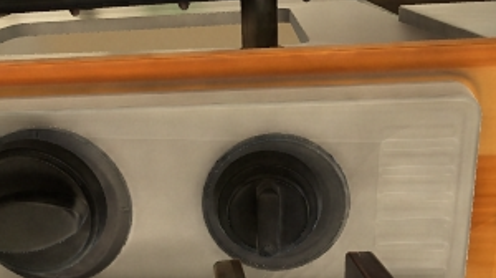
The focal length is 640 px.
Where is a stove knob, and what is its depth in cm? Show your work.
Position in the image: (268, 201)
Edges: (230, 239), (305, 163)
Size in the image = √((305 − 230)² + (239 − 163)²) = 107 px
Actual size ≈ 3.5 cm
Depth = focal length × actual size ÷ size in the image = 640 × 3.5 ÷ 107 = 20.9 cm
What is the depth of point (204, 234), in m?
0.228
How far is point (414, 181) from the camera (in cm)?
21.3
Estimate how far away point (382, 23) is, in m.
0.356
